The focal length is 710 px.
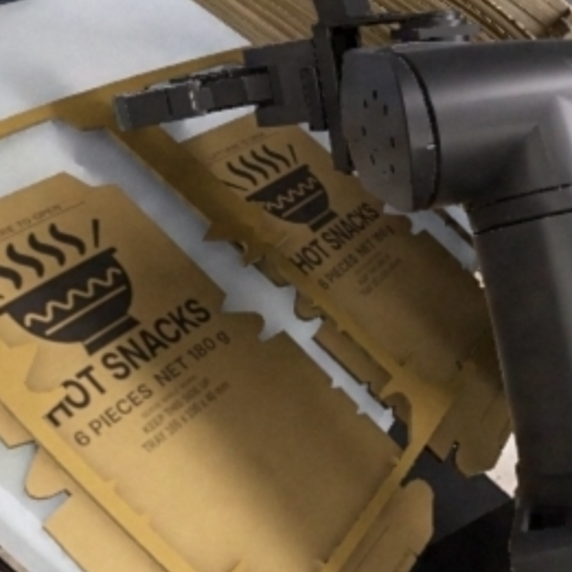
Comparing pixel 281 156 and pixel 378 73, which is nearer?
pixel 378 73

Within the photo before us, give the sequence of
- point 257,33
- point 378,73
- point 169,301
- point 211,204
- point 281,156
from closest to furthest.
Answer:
point 378,73, point 169,301, point 211,204, point 281,156, point 257,33

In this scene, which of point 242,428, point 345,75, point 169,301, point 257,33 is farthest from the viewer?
point 257,33

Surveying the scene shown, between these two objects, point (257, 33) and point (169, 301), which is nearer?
point (169, 301)

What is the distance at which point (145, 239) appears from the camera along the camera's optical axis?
19.85 inches

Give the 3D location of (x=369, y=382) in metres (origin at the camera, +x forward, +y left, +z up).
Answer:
(0.526, -0.063, -0.072)

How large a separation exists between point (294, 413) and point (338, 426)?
0.035 metres

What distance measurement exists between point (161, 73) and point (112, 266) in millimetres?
255

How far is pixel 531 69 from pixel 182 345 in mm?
277

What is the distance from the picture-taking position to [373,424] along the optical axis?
1.634ft

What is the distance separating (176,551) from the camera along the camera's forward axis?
36.4cm

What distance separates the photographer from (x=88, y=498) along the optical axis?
360mm

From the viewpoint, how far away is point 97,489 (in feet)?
1.181

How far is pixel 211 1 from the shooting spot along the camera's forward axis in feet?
2.598

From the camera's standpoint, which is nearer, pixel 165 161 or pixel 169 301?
pixel 169 301

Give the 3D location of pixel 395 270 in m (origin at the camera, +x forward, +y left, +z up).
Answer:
(0.630, -0.098, 0.015)

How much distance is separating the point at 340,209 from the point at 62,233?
0.892 ft

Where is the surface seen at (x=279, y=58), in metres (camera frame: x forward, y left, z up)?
(0.433, 0.004, 0.145)

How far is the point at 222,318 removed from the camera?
0.491 m

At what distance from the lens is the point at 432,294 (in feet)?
2.087

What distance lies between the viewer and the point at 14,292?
1.381 feet

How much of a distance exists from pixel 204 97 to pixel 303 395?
21.5 centimetres

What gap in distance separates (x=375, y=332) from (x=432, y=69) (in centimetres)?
30.0
